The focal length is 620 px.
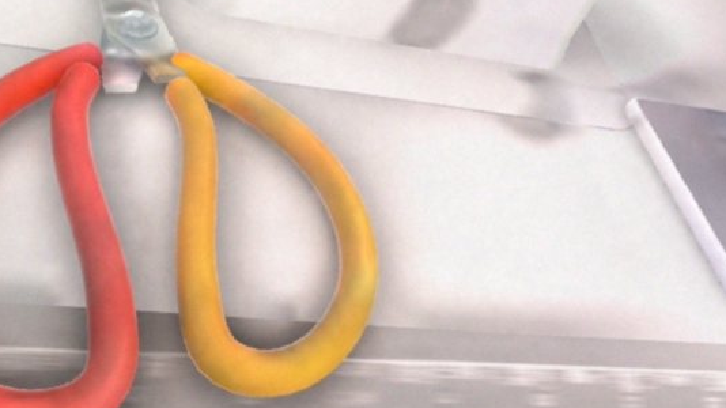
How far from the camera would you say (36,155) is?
152 millimetres

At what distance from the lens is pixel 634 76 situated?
26.7cm

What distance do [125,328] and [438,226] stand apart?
0.301 feet

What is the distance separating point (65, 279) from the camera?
135 millimetres

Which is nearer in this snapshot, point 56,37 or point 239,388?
point 239,388

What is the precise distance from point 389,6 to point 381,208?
3.38 inches

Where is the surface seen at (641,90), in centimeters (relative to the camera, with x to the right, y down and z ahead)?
(11.5, -4.7, 26.2)

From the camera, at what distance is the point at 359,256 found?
0.151 metres

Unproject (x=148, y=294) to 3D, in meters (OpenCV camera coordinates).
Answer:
(-0.049, 0.021, 0.139)

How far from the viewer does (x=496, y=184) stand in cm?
19.8

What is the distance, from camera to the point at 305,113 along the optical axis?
19.2 cm

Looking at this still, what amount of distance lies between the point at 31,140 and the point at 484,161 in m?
0.135

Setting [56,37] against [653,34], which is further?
[653,34]

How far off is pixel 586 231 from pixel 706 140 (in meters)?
0.079

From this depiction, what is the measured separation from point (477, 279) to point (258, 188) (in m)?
0.065

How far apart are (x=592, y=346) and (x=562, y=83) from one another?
0.116 meters

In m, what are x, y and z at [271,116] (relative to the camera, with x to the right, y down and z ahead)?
(-0.026, -0.025, 0.172)

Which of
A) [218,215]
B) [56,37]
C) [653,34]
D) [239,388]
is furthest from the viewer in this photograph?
[653,34]

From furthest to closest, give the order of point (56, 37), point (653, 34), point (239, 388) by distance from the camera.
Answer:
point (653, 34), point (56, 37), point (239, 388)

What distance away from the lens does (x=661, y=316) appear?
18.4 cm

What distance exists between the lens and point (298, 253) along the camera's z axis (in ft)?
0.520

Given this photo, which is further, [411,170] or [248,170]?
[411,170]

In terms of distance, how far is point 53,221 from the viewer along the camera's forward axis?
14.2 centimetres
